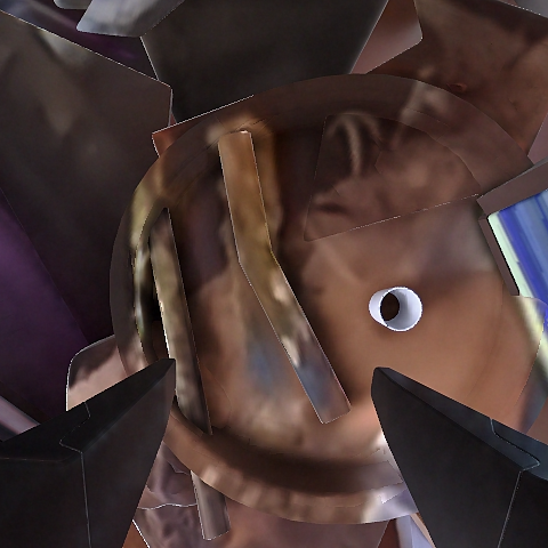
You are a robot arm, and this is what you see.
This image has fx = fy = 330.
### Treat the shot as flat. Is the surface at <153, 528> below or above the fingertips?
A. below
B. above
A.

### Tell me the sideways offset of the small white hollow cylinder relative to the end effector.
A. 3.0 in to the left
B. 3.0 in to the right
B.

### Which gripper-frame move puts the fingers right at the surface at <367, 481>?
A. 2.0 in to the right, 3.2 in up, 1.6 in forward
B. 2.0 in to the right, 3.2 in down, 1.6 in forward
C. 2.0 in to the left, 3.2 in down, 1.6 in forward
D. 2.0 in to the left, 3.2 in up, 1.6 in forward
B.

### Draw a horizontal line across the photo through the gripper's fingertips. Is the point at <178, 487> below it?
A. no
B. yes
B.

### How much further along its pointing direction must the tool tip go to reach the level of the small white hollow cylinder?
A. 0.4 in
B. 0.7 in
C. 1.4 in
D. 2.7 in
D.

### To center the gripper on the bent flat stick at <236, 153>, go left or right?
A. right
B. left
B.

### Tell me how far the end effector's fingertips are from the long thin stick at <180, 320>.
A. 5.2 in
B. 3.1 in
B.

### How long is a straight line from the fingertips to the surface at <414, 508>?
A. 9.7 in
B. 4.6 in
B.

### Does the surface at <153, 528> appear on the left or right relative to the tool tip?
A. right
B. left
B.

